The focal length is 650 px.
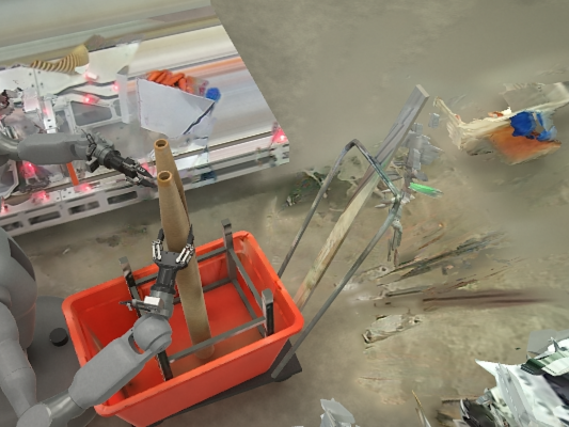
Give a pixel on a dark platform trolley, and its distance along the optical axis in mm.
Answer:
(288, 361), 2417 mm

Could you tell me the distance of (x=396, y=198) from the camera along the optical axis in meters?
1.966

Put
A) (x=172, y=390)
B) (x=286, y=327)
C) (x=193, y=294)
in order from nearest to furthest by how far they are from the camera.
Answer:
(x=193, y=294) → (x=172, y=390) → (x=286, y=327)

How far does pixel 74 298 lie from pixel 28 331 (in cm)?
17.3

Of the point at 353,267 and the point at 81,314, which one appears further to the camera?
the point at 81,314

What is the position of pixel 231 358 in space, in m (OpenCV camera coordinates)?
(-0.166, 0.448, 2.020)

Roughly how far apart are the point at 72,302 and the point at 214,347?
49.8 centimetres

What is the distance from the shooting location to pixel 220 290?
2409 millimetres

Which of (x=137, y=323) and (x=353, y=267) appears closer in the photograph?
(x=137, y=323)

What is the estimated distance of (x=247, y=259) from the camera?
237.7 centimetres

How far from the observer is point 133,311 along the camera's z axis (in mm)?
2323

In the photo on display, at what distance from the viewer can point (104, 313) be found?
226.3 cm

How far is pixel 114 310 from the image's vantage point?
89.64 inches

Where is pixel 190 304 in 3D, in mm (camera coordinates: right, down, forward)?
(-282, 274, 1954)

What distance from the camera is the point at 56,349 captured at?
7.529 ft

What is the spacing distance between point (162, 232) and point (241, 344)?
676mm

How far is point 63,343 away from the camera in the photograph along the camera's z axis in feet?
7.549

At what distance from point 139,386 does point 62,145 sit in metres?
0.897
